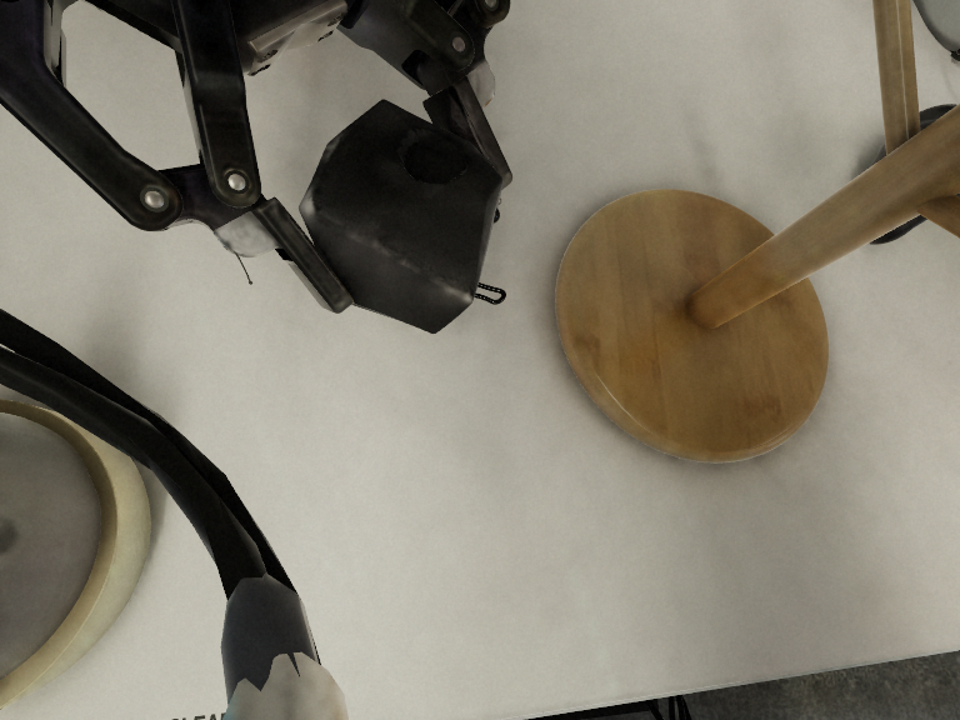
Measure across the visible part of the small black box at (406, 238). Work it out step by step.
True size ~ 6.4 cm
Opposite edges: (371, 310), (458, 136)
Size in pixels = sqrt((458 - 371)**2 + (310 - 136)**2) = 195 px
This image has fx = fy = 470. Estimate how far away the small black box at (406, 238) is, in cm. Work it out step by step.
Distance from the camera = focal length * true size / size in pixels = 470 * 6.4 / 195 = 15.4 cm
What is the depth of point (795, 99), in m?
0.346
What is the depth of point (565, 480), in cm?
23.7
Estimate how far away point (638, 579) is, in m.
0.229
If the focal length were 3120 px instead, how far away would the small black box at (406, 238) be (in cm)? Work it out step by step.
Distance from the camera = focal length * true size / size in pixels = 3120 * 6.4 / 195 = 102.4 cm
